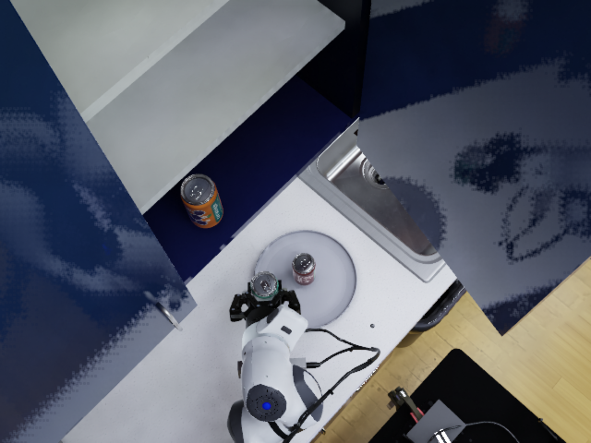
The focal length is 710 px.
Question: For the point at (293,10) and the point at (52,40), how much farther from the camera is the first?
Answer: 309 mm

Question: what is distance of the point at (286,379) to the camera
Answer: 1207 mm

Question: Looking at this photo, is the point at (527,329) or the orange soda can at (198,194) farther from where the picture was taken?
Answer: the point at (527,329)

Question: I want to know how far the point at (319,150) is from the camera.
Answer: 1248 mm

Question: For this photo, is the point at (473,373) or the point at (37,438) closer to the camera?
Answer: the point at (37,438)

